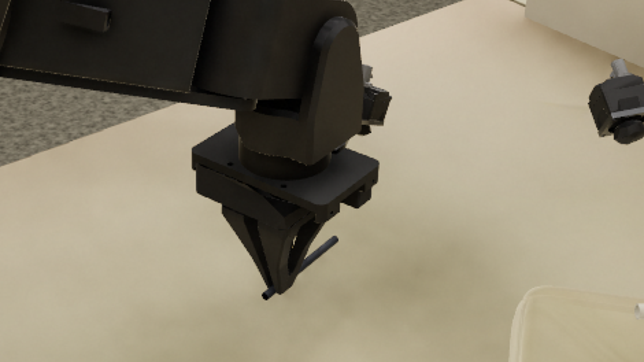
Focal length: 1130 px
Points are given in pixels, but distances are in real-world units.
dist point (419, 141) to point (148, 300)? 308 mm
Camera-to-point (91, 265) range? 807 mm
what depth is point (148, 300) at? 776 mm
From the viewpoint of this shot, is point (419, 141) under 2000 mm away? Yes
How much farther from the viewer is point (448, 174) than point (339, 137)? 268 mm
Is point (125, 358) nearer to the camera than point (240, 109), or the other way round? Point (240, 109)
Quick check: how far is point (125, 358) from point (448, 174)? 333 mm
